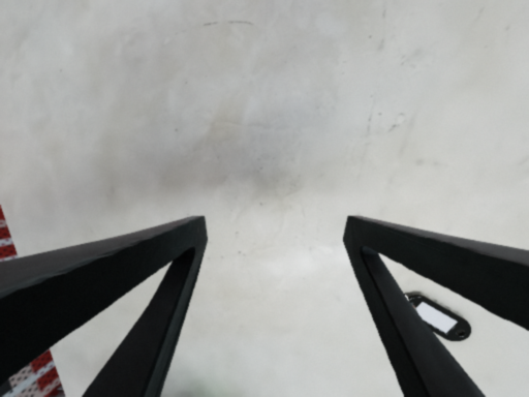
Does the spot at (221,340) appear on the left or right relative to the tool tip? Left.
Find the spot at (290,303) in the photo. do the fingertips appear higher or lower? Higher.
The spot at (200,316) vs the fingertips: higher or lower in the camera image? Lower.
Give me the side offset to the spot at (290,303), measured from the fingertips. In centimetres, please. 2.0 centimetres to the right.
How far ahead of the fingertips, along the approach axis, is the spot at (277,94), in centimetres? 10.5 centimetres.
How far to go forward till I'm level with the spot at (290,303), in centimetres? 3.9 centimetres.
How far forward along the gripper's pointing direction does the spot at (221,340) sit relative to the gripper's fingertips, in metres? 0.035 metres.
